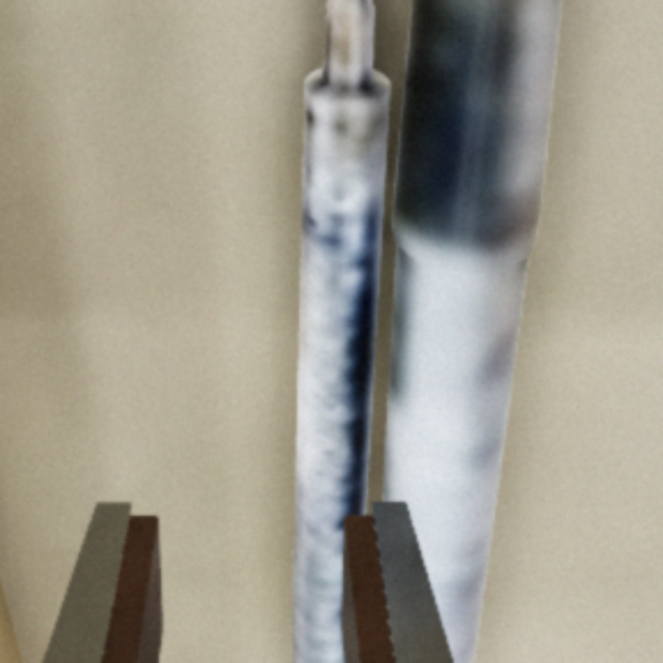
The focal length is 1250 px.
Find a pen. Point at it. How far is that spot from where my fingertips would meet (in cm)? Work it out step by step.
Where the fingertips would meet: at (252, 570), depth ≈ 13.6 cm
Pen: at (362, 116), depth ≈ 15.7 cm
Ahead = object depth − fingertip depth = 15.7 − 13.6 = 2.1 cm
Right of the fingertips ≈ 1.4 cm
Down from the fingertips ≈ -5.3 cm
Distance = √(ahead² + right² + down²) = √(2.1² + 1.4² + (-5.3)²) = 5.9 cm
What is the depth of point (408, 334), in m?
0.172
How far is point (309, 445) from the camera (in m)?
0.191
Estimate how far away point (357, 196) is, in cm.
16.3
